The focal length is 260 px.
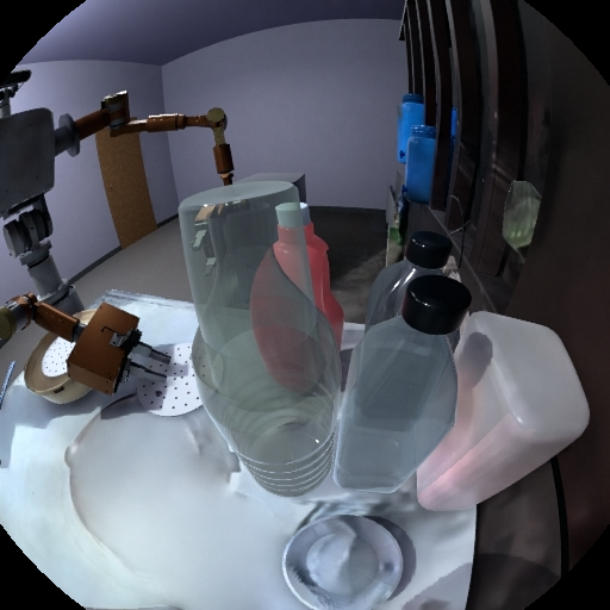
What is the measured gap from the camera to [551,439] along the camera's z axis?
8.9 centimetres

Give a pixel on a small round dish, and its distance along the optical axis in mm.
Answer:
(349,574), 157 mm

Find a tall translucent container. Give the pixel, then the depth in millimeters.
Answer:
(236, 307), 107 millimeters

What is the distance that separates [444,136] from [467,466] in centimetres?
85.8

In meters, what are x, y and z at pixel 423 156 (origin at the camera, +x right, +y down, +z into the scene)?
(0.405, -0.507, 0.719)

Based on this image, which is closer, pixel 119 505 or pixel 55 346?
pixel 119 505

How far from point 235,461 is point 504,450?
0.973 ft

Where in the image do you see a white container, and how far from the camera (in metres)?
(510, 361), 0.136 metres

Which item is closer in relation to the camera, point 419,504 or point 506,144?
point 419,504

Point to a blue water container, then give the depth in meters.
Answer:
[419, 188], 0.790 meters

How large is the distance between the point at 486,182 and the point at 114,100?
1098mm

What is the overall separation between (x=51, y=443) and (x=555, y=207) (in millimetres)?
802

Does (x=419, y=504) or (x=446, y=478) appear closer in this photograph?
(x=446, y=478)

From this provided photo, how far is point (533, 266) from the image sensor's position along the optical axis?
0.224 m

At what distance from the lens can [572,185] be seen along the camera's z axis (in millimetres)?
134

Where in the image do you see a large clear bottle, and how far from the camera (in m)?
[299,384], 0.128 m

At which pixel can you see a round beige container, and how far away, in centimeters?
(61,393), 29.5 centimeters

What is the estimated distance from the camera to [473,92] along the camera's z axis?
0.355 metres

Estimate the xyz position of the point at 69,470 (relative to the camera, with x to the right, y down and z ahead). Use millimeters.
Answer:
(-370, 259, 224)

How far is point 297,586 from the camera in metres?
0.139

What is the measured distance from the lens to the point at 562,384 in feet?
0.359

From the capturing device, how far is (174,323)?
52.6 cm

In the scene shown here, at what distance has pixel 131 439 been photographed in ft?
0.964
